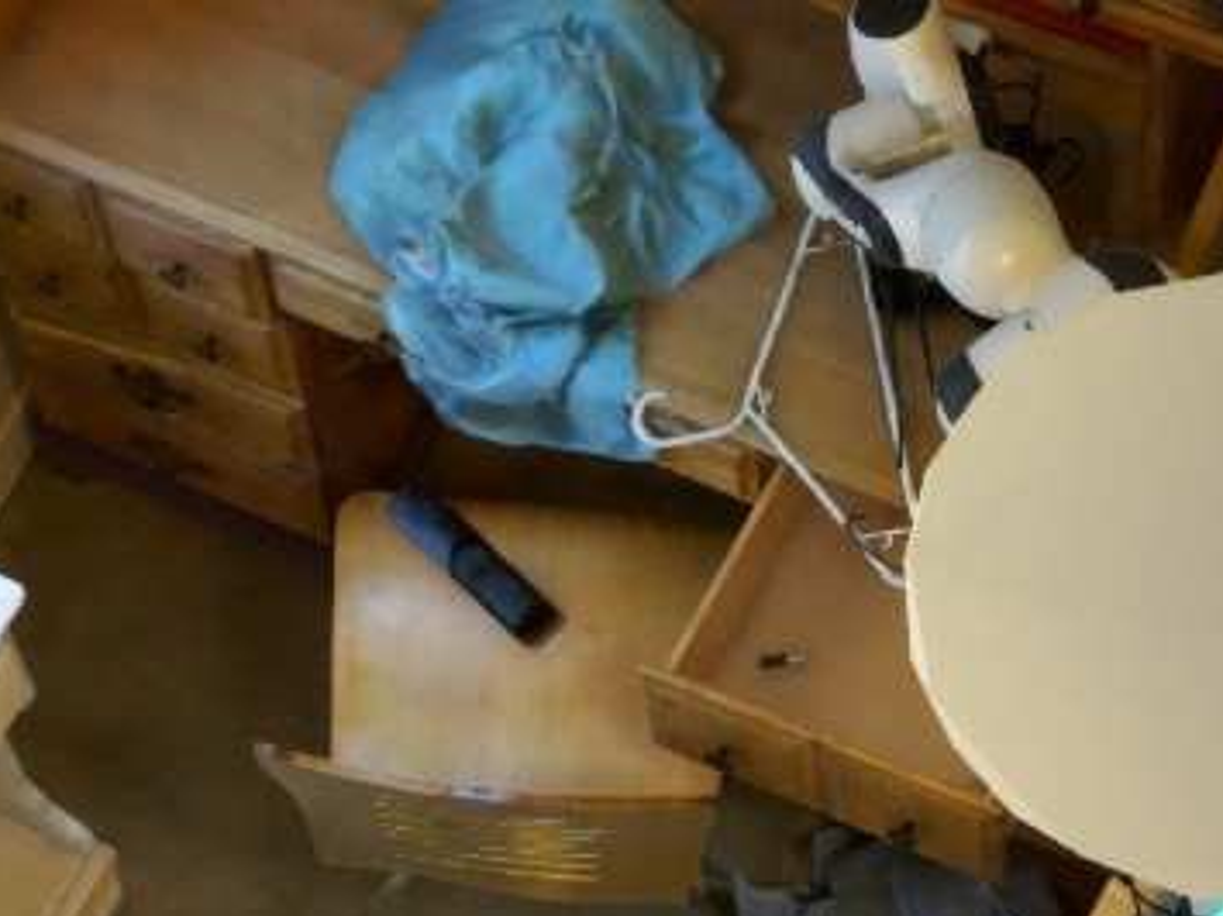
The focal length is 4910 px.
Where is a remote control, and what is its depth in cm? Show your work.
Position in the image: (459, 563)
Edge pixels: (399, 490), (549, 640)
Size in pixels = √((549 - 399)² + (640 - 490)²) = 212 px
Physical size ≈ 22.0 cm
Distance from the camera = focal length · physical size / size in pixels = 4910 · 22.0 / 212 = 509.5 cm
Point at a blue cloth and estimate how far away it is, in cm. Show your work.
Position in the image: (539, 194)
Edge pixels: (355, 113), (685, 278)
Size in pixels = √((685 - 355)² + (278 - 113)²) = 369 px
Physical size ≈ 36.2 cm
Distance from the camera = focal length · physical size / size in pixels = 4910 · 36.2 / 369 = 481.7 cm
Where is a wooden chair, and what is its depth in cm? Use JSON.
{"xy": [511, 731], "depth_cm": 478.2}
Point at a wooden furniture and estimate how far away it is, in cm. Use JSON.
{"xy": [136, 229], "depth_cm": 476.8}
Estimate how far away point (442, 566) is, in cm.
484.0
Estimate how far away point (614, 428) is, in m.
4.573
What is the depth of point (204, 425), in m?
5.117
